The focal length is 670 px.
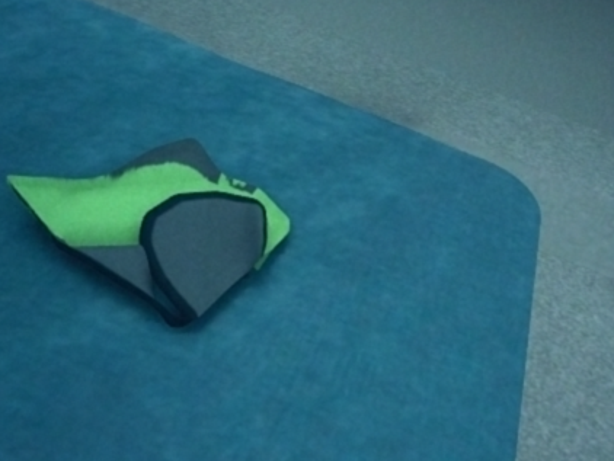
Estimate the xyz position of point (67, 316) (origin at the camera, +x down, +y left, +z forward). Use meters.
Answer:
(0.054, 0.146, 0.421)

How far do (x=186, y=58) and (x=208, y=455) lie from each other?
44.4cm

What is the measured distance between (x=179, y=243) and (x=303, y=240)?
0.101 meters

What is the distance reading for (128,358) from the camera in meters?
0.405

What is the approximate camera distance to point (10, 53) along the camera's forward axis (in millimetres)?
633

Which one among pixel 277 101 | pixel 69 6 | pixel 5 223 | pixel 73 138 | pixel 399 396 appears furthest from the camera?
pixel 69 6

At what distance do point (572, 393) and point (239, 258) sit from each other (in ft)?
4.052

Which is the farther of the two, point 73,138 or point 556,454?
point 556,454

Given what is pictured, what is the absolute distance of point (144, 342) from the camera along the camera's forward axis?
416 millimetres

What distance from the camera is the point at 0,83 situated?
594 mm

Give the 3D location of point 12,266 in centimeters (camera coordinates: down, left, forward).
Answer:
(2.5, 18.6, 44.3)

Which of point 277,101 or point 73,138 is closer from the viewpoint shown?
point 73,138

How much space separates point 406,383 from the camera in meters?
0.430

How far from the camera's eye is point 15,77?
605 mm

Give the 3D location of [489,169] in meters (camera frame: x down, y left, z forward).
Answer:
(-0.060, -0.181, 0.658)

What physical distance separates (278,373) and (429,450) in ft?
0.346

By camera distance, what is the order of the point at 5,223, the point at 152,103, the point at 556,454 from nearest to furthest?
1. the point at 5,223
2. the point at 152,103
3. the point at 556,454

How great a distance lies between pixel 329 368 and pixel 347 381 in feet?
0.048

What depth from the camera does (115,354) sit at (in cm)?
40.5

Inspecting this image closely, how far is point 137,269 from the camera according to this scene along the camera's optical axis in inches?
17.58

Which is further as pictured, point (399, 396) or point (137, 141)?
point (137, 141)

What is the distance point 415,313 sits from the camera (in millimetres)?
482

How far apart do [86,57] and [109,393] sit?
37.9 cm
